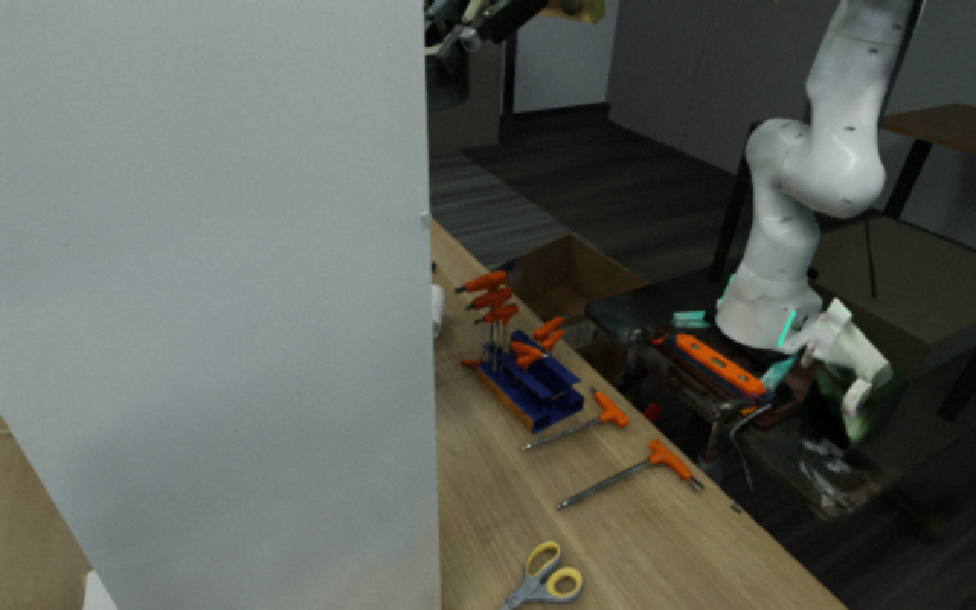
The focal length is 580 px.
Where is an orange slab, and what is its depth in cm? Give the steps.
Position in the image: (744, 385)
Endpoints: (668, 335), (771, 404)
Apparent span = sqrt((771 - 668)^2 + (404 - 335)^2) = 124 px
Actual span ≈ 22.3 cm
Depth = focal length * actual span / apparent span = 580 * 22.3 / 124 = 104.3 cm
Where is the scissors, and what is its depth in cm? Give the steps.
Position in the image: (522, 595)
Endpoints: (523, 574), (572, 602)
Apparent span = sqrt((572 - 523)^2 + (602 - 574)^2) = 56 px
Actual span ≈ 7.7 cm
Depth = focal length * actual span / apparent span = 580 * 7.7 / 56 = 79.8 cm
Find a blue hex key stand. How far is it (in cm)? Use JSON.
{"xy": [549, 378], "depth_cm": 112.2}
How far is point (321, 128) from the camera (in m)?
0.367
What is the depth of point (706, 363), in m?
1.082
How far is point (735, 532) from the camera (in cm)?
91.3
